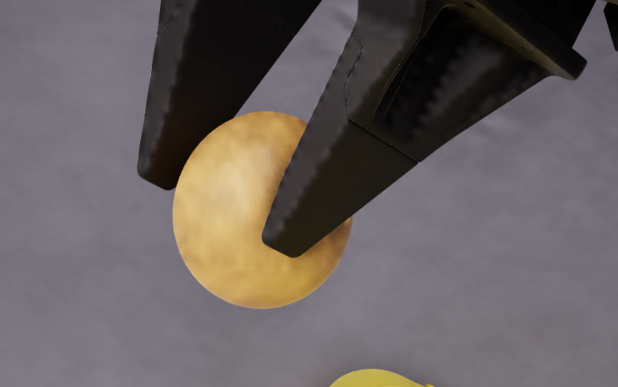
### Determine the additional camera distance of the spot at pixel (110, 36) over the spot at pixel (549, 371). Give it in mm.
103 mm

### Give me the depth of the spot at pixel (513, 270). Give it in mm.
500 mm

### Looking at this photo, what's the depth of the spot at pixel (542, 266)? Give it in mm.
502 mm

